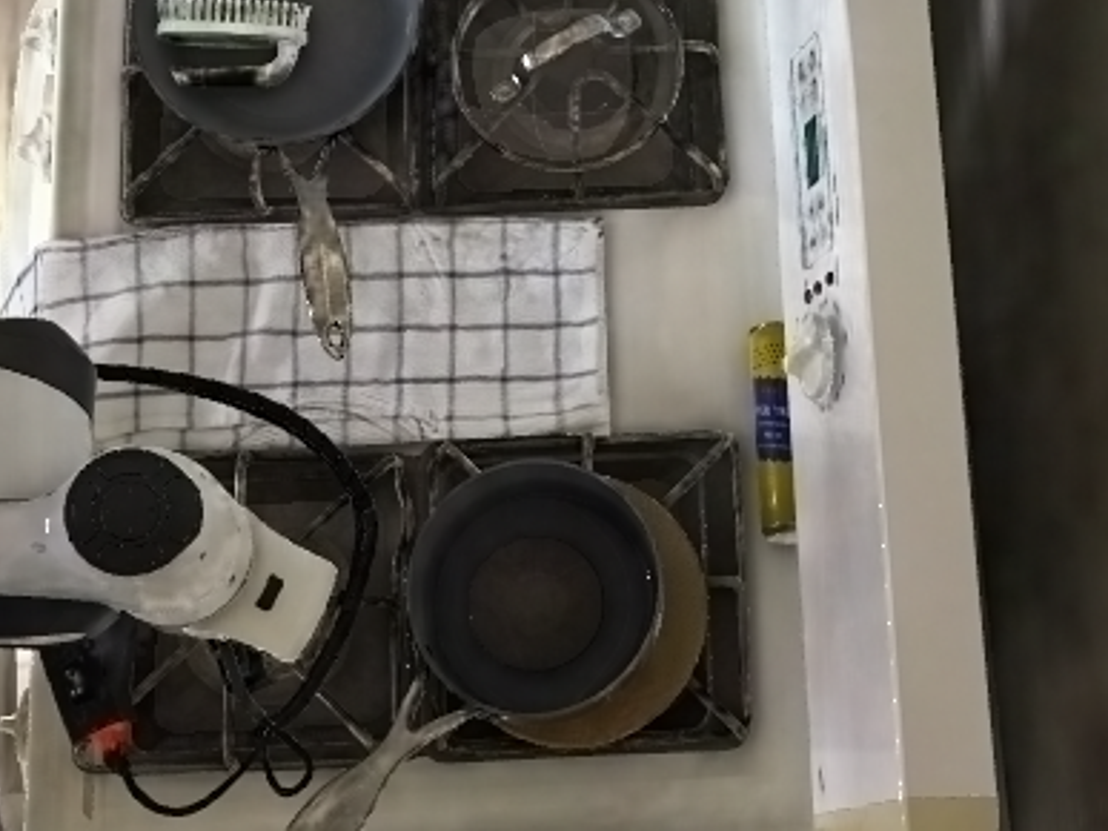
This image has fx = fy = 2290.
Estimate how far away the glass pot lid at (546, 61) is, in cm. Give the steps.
Real size: about 16.9 cm
Edge pixels: (450, 61), (684, 61)
Size in pixels = 684 - 450 = 234 px
Distance from the camera = focal length * real size / size in pixels = 2290 * 16.9 / 234 = 165.4 cm
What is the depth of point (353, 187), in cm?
169.9
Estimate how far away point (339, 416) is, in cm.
161.6
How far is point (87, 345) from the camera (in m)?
1.61
